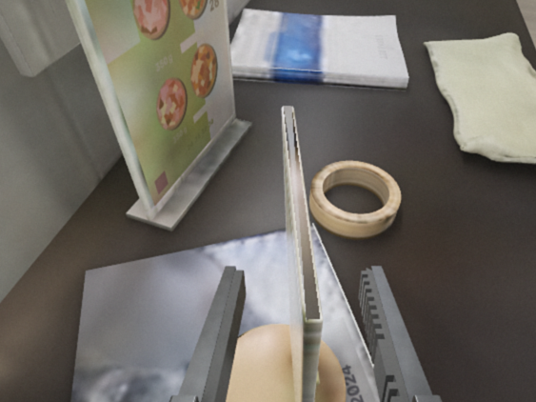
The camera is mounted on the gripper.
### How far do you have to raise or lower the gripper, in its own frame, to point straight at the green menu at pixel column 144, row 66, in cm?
Up by 4.3cm.

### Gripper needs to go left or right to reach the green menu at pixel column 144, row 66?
Left.

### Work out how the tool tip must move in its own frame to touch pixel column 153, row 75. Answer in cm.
Left by 13.4cm, up by 3.4cm, forward by 26.5cm.

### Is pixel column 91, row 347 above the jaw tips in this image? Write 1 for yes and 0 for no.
0.

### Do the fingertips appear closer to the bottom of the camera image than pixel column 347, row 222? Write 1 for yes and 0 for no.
1.

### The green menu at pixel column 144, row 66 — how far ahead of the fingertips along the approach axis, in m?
0.252m.

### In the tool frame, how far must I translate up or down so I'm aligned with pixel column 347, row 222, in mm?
Down by 106mm.

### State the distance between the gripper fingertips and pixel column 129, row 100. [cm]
27.6cm.

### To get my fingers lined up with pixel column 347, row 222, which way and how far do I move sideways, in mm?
Right by 49mm.

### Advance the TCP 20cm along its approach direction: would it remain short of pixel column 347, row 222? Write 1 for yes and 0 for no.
1

